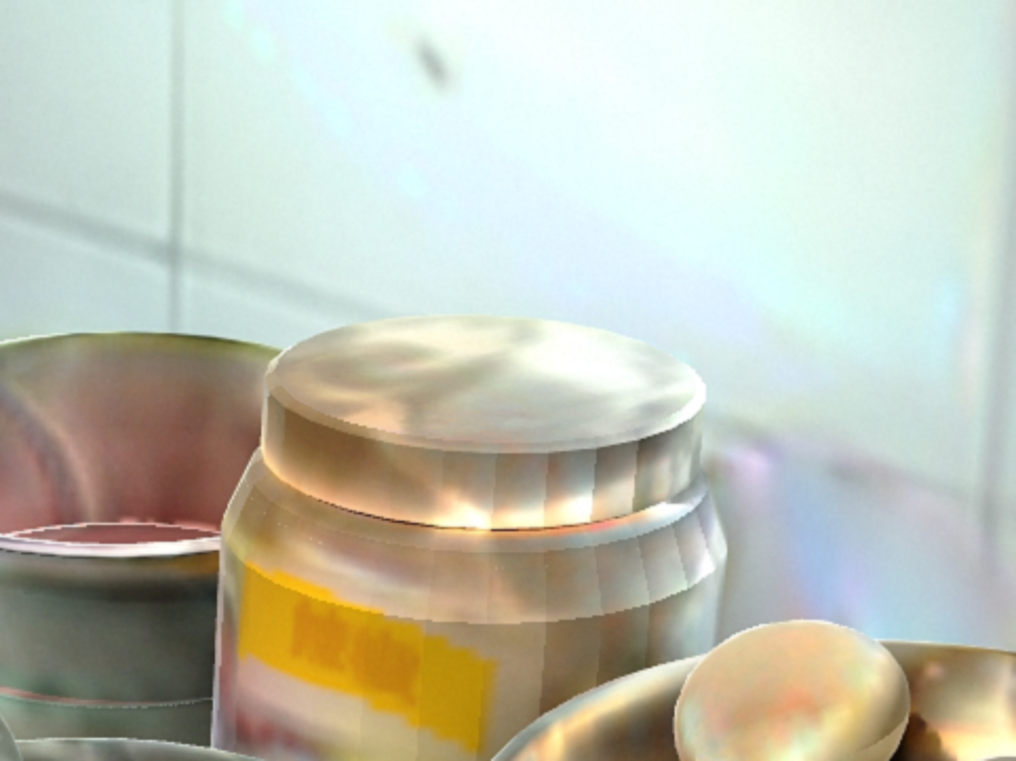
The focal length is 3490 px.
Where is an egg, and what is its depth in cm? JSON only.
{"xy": [747, 713], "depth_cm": 73.4}
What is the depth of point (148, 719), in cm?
88.2
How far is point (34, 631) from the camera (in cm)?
87.5
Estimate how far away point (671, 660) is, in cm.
78.3
